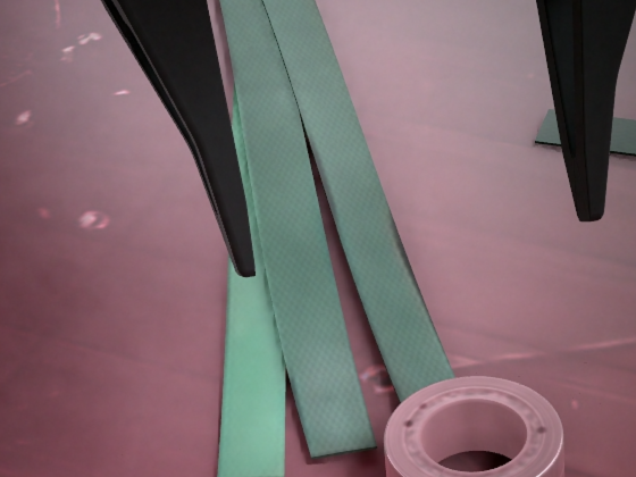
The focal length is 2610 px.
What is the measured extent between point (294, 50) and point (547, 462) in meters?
0.202

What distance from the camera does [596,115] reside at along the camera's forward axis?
1.905 feet

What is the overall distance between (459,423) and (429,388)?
1.1 cm

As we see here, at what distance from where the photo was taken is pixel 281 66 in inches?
29.54

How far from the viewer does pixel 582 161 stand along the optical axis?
1.929ft

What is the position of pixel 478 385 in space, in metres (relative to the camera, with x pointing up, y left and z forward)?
(-0.035, -0.038, 0.615)

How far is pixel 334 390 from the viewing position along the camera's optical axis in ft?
2.098

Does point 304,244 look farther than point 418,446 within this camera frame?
Yes

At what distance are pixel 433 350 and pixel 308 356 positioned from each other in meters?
0.031

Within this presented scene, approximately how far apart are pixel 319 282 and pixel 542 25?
0.097 m

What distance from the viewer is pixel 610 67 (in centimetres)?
57.7

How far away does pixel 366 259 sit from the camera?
67.8cm

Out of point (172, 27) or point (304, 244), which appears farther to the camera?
point (304, 244)

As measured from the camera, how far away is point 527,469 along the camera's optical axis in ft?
1.941

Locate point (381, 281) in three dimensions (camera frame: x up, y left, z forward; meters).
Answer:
(-0.011, -0.016, 0.671)

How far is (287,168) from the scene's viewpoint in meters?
0.711

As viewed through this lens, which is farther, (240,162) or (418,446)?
(240,162)

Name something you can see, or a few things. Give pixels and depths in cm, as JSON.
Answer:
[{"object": "tape roll", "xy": [540, 461], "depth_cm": 59.3}, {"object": "green strip", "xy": [292, 285], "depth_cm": 67.2}]
